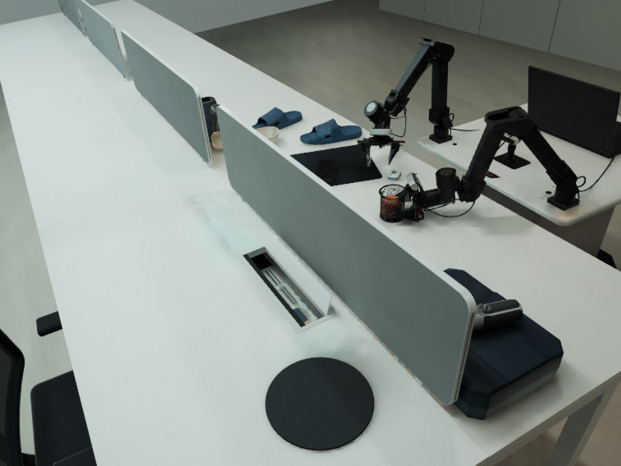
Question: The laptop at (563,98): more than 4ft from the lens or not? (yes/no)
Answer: yes

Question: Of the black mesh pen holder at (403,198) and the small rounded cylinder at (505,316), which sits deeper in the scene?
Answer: That's the black mesh pen holder.

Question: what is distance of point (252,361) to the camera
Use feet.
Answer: Roughly 4.0ft.

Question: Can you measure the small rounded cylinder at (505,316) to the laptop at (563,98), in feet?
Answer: ~3.9ft

